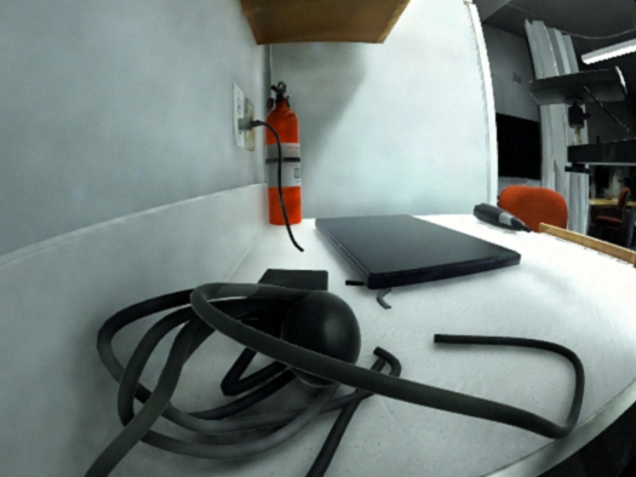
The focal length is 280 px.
Where along the depth axis is the fridge door at (x=491, y=133), counting from the camera (cm)? Answer: 76.7 centimetres.
How much distance separates the camera from point (x=565, y=306) (cm)? Answer: 19.0 centimetres.
How far is point (x=155, y=178) from point (x=118, y=328) (cm)? Answer: 14.1 centimetres.
is point (x=118, y=328) nearer to camera compared to point (x=359, y=137) Answer: Yes.
Is point (x=155, y=178) or point (x=309, y=170) the nearer one? Answer: Point (x=155, y=178).
Who is nearer to the camera, point (x=135, y=145) or point (x=61, y=252)? Answer: Point (x=61, y=252).
what is distance between point (x=309, y=170) and the fridge door at (x=491, y=133)
[cm] Answer: 64.1 centimetres.
What distance separates point (x=565, y=306) from point (x=359, y=137) (cm)? Answer: 68.0 centimetres.
